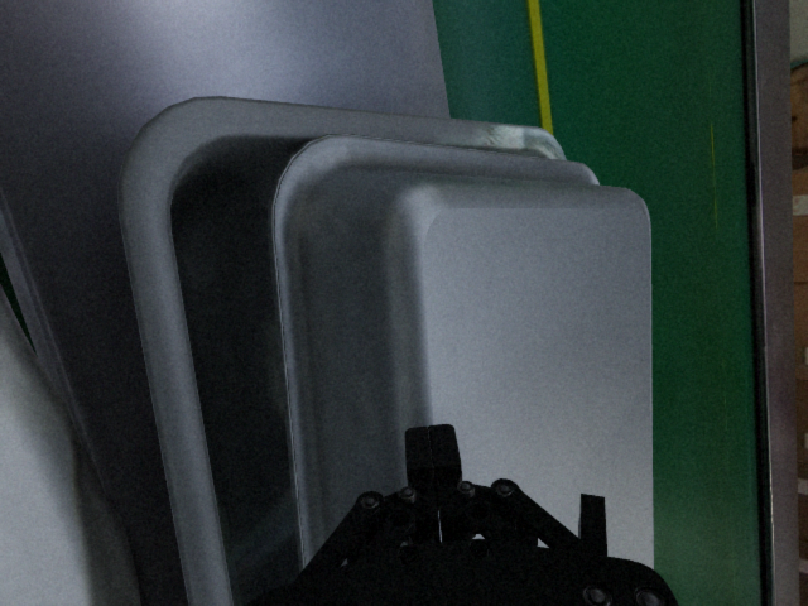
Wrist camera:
Are my fingertips within 9.9 centimetres of pixel [628, 237]? Answer: No
Robot, how far up or down in your own frame do you need to shift to line up with pixel [160, 578]? No need to be exact. Spell it out. Answer: Eight centimetres down
Sideways distance, fingertips to pixel [160, 578]? No need to be exact. Spell it out. Answer: Eleven centimetres left
gripper-frame offset to pixel [230, 557]? No need to be exact. Spell it out. Answer: Nine centimetres left / nine centimetres down / three centimetres forward
Forward gap along the tool axis between gripper tips and pixel [160, 578]? No need to be exact. Spell it out. Answer: Two centimetres
